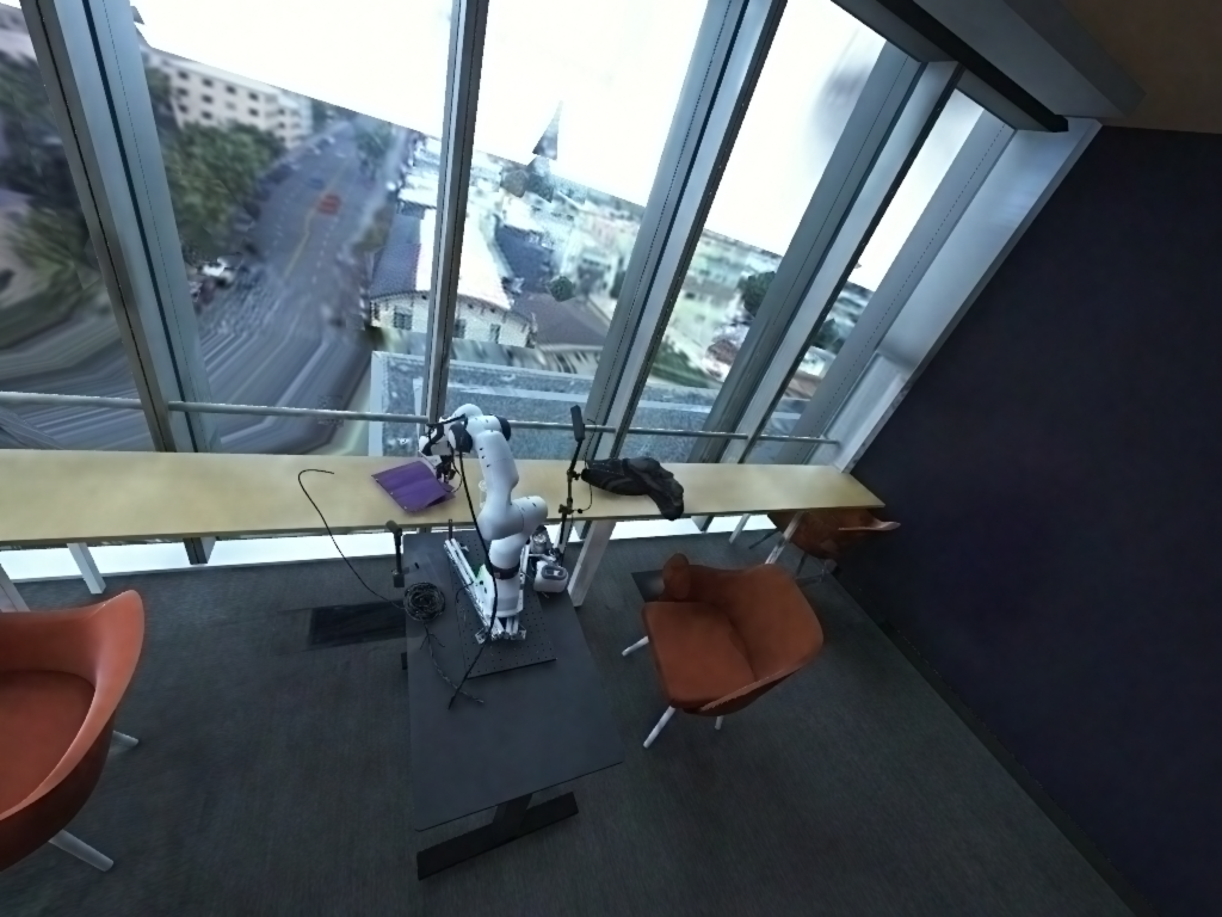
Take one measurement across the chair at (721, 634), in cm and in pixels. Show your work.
True size ≈ 76.3 cm
Edges: (651, 652), (813, 612)
Size in pixels = sqrt((813 - 651)^2 + (652 - 612)^2) = 167 px
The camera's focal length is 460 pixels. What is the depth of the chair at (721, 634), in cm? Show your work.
Depth = focal length * true size / size in pixels = 460 * 76.3 / 167 = 210.2 cm
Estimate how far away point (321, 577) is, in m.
2.380
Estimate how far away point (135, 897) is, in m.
1.372
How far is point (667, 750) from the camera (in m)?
2.178
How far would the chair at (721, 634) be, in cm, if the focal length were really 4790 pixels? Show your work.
Depth = focal length * true size / size in pixels = 4790 * 76.3 / 167 = 2188.5 cm
